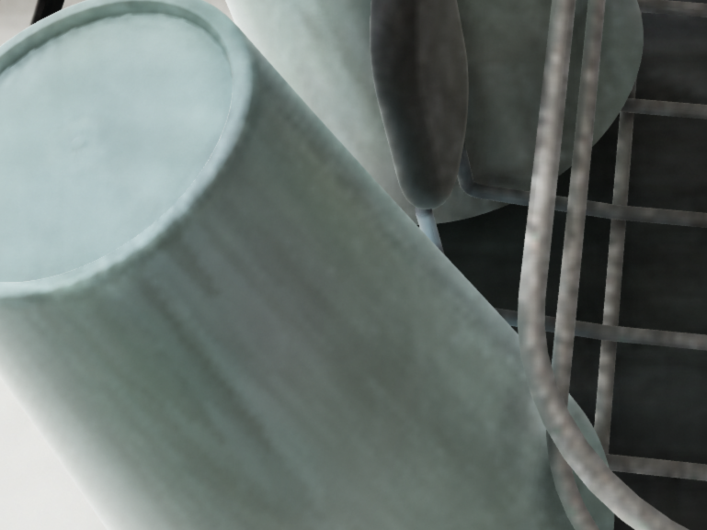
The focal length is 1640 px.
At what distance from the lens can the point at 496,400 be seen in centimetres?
26.9

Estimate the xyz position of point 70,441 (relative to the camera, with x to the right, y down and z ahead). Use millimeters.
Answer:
(-42, 26, 241)

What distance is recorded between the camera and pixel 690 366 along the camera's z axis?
36.1cm

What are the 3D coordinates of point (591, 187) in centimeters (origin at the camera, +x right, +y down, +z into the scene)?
(5.7, -1.8, 38.9)

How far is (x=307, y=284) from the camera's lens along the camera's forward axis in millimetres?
229

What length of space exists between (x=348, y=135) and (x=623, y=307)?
2.97 inches

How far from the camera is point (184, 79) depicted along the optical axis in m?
0.23

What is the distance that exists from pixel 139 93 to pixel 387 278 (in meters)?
0.05

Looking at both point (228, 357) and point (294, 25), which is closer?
point (228, 357)

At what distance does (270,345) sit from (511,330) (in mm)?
77

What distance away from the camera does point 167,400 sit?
0.23 m

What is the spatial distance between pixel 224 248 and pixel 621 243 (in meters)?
0.15

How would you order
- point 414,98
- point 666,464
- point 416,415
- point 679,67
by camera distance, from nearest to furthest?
1. point 416,415
2. point 414,98
3. point 666,464
4. point 679,67

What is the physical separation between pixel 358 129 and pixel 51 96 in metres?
0.12

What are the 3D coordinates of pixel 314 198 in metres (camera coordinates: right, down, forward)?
(-0.005, -0.009, 0.230)

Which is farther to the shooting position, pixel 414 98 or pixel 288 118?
pixel 414 98

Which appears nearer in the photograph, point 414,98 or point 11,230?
point 11,230

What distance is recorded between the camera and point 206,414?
230 millimetres

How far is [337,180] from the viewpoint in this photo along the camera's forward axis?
0.24m

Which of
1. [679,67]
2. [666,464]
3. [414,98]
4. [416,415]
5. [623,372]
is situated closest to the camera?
[416,415]

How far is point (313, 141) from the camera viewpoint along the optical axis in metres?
0.23

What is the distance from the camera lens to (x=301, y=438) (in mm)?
238
